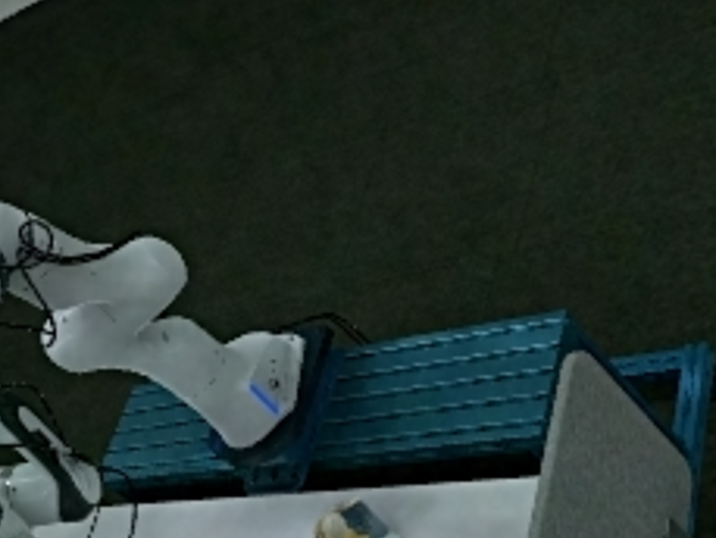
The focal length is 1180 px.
camera depth of point (304, 505): 1.96 meters
point (567, 498) ↔ point (598, 308) distance: 1.41 meters
estimated 3D distance, point (439, 442) to point (508, 267): 1.12 meters
proximity winner point (508, 267) vs point (223, 414): point (223, 414)
point (101, 248) depth from viewpoint: 1.76 meters
point (439, 442) camera range: 1.85 meters
farther from viewpoint point (567, 498) vs point (598, 308): point (598, 308)
